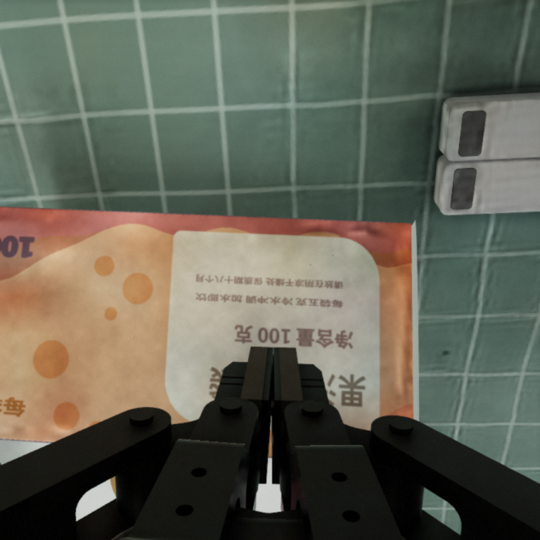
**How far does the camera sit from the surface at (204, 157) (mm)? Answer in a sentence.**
In camera coordinates, the surface at (204, 157) has a depth of 295 mm.

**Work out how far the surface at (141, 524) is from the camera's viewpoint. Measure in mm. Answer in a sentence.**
From the viewpoint of this photo, the surface at (141, 524) is 70 mm away.

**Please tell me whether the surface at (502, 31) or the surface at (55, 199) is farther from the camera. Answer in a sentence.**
Of the pair the surface at (502, 31) and the surface at (55, 199), the one farther out is the surface at (55, 199).

